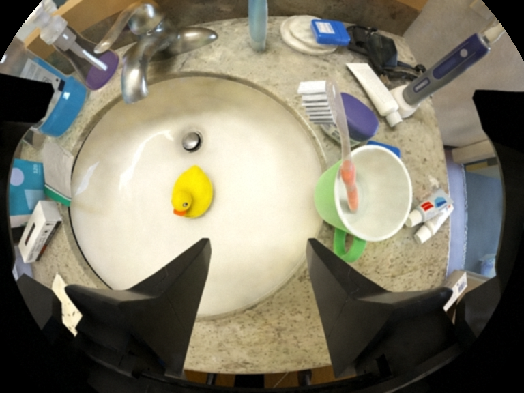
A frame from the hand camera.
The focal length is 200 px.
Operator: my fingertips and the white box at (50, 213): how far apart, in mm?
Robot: 352 millimetres
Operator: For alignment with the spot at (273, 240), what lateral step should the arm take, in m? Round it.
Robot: 0.02 metres right
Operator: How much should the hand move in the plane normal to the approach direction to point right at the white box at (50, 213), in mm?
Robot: 341 millimetres left and 34 millimetres down
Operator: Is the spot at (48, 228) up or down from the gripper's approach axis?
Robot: Down
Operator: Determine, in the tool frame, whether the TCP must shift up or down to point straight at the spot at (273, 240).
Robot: Down
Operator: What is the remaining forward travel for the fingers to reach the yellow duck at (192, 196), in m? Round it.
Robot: 0.20 metres
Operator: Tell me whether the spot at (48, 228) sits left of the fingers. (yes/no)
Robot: Yes
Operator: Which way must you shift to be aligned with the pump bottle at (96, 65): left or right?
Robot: Left
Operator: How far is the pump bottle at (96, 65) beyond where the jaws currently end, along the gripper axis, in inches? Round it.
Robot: 6 inches
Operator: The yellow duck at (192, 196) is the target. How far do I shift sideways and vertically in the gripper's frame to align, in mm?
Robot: 112 millimetres left and 57 millimetres down
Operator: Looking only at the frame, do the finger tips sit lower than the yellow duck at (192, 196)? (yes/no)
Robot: Yes
